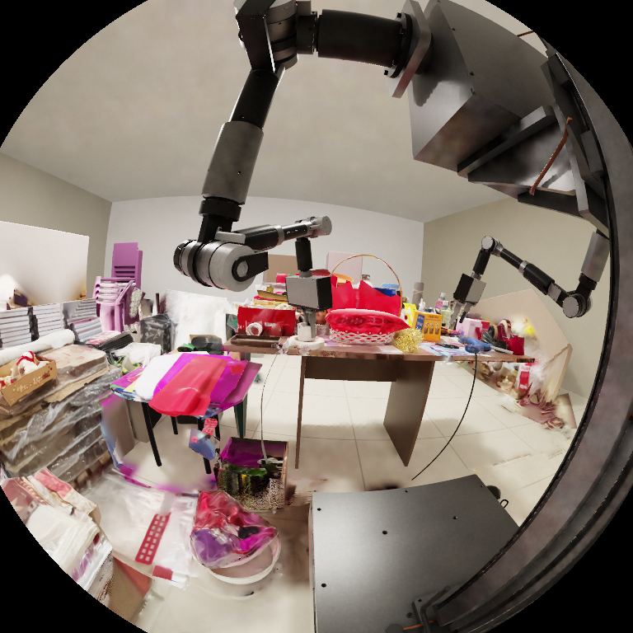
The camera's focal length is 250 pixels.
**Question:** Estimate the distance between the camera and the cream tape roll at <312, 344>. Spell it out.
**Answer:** Sixty-eight centimetres.

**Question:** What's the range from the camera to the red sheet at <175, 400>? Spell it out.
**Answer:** Sixty-seven centimetres.

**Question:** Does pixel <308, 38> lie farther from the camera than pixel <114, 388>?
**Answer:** Nope.

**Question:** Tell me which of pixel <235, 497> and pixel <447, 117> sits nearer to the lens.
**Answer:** Pixel <447, 117>.

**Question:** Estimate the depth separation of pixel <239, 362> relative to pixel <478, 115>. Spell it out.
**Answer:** Ninety-three centimetres.

